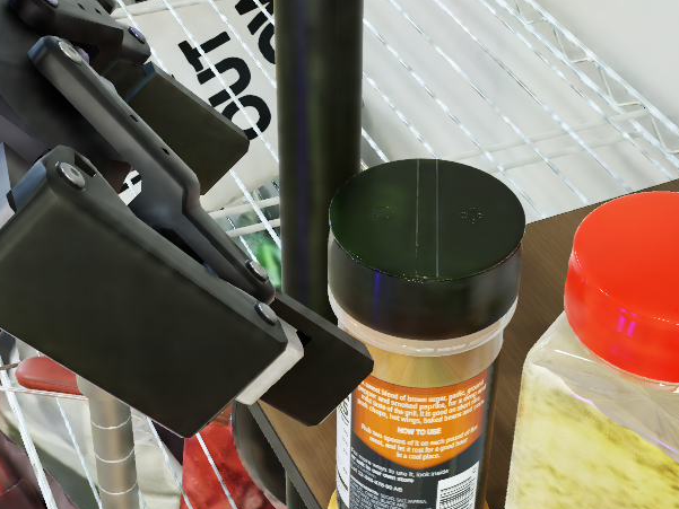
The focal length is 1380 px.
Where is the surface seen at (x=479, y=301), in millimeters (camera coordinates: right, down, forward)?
(37, 13, 370)

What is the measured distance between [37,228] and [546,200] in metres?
0.90

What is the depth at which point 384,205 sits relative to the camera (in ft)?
1.26

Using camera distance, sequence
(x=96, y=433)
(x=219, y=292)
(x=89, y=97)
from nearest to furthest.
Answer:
1. (x=219, y=292)
2. (x=89, y=97)
3. (x=96, y=433)

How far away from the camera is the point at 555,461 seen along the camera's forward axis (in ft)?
1.25

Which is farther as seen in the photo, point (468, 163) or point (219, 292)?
point (468, 163)

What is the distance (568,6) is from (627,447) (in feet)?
2.27

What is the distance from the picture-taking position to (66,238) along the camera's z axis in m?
0.23

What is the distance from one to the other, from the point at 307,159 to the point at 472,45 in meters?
0.71

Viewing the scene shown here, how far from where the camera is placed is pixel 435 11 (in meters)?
1.20

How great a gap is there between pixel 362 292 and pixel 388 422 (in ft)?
0.16

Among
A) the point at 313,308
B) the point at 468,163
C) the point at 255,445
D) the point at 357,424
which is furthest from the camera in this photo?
the point at 468,163

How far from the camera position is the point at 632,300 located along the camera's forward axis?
33.9 cm

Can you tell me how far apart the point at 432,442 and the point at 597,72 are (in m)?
0.64

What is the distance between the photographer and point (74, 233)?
0.748ft

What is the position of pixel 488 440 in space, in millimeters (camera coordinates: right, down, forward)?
(46, 57, 423)

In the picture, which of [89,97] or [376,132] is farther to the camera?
[376,132]

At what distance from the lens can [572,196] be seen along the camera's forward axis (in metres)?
1.06

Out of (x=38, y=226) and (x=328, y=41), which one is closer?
(x=38, y=226)

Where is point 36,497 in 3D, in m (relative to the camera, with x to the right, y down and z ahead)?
(-0.327, 0.263, 1.482)

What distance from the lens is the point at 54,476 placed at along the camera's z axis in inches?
57.25

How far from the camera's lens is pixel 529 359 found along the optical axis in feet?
1.22

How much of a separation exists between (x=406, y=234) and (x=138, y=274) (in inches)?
5.84
